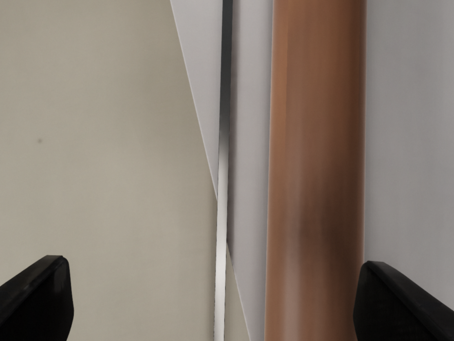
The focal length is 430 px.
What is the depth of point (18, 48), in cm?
22.7
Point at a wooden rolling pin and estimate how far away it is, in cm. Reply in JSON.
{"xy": [326, 281], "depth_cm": 16.4}
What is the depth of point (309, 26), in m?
0.171
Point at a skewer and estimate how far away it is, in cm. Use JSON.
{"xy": [223, 141], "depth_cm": 20.6}
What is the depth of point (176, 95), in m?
0.225
